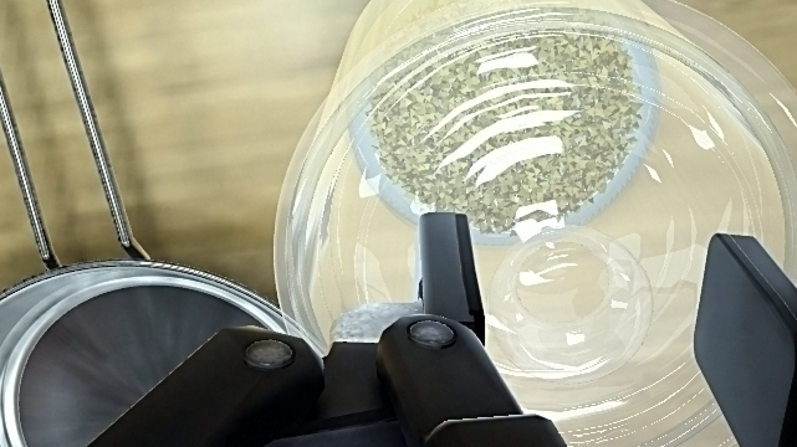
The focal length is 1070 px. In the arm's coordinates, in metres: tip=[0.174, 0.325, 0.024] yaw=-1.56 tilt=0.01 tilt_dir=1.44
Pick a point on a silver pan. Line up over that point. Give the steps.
Silver pan: pixel (64, 360)
Spot straight below the gripper: (572, 249)
Gap right in the picture ~ -0.116 m
Gap up in the picture ~ -0.088 m
Picture right, in the arm's axes = (cos(yaw), sin(yaw)) = (cos(-1.56), sin(-1.56)) = (0.011, -1.000)
Picture up, in the arm's axes = (-sin(yaw), cos(yaw)) = (1.000, 0.011)
Move = gap right * picture right + gap up * picture up = -0.116 * (0.011, -1.000) + (-0.088) * (1.000, 0.011) = (-0.089, 0.115) m
New position = tip + move = (0.174, 0.325) + (-0.089, 0.115) = (0.085, 0.440) m
Distance to move = sqrt((-0.089)**2 + 0.115**2) = 0.145 m
Already lined up (within 0.02 m)? 0.145 >= 0.02, so no
